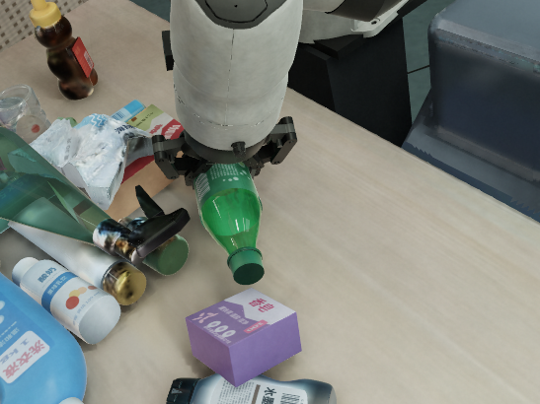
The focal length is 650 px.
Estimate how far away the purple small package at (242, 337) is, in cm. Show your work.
Actual span ≈ 9.5 cm
Edges: (197, 358), (296, 313)
Span in pixels = √((296 − 197)² + (358 − 313)²) = 109 px
Distance = focal length × actual span ÷ span in pixels = 650 × 9.5 ÷ 109 = 56.7 cm
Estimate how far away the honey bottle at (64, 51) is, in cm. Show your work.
Actual span ≈ 11.7 cm
Edges: (51, 24), (86, 97)
Span in pixels = √((86 − 51)² + (97 − 24)²) = 81 px
Distance = focal length × actual span ÷ span in pixels = 650 × 11.7 ÷ 81 = 93.9 cm
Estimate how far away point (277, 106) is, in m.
0.495
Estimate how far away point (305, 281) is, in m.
0.620
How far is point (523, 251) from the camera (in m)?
0.579
